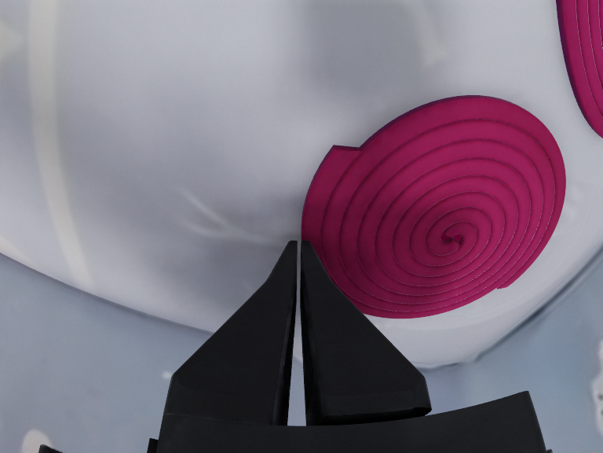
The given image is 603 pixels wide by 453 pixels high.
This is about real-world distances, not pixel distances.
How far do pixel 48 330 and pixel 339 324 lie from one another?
0.18 metres

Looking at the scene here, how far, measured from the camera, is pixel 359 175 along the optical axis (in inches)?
3.79

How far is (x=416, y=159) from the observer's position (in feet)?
0.30

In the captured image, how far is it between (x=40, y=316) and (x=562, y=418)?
34.6cm

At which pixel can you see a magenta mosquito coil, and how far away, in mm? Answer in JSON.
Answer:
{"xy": [393, 250], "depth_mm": 119}

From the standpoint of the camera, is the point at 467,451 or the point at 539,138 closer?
the point at 467,451

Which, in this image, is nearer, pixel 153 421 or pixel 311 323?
pixel 311 323

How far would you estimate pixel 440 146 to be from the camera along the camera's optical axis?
8.9 cm

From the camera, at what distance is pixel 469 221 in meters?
0.11

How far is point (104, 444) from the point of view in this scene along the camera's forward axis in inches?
3.94

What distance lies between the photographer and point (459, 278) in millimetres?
132

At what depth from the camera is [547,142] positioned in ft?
0.27

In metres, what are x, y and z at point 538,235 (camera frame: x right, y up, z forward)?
(0.117, -0.004, 0.113)

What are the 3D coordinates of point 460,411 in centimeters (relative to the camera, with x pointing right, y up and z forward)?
(2.7, -3.2, 3.8)

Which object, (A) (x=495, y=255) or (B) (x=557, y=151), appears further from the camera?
(A) (x=495, y=255)

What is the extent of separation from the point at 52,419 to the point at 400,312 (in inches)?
8.08

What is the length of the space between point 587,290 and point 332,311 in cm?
19.2

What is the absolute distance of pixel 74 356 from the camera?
12.6 centimetres
